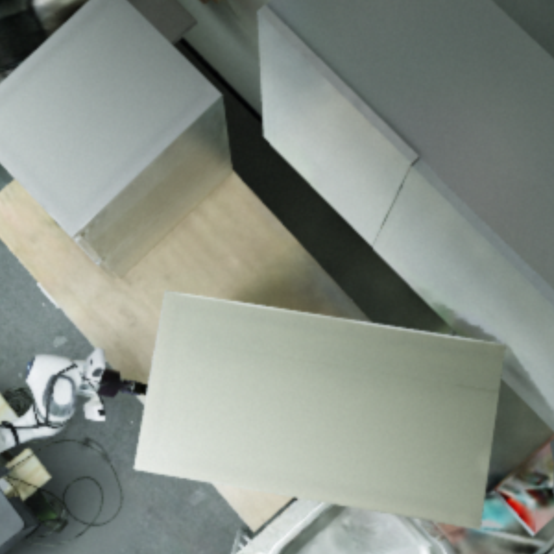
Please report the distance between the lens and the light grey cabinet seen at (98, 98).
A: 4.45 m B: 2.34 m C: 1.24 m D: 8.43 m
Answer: B
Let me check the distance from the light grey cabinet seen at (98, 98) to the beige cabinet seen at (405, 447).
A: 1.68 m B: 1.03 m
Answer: B
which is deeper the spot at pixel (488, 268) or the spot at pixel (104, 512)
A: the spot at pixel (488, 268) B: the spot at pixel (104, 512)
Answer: B
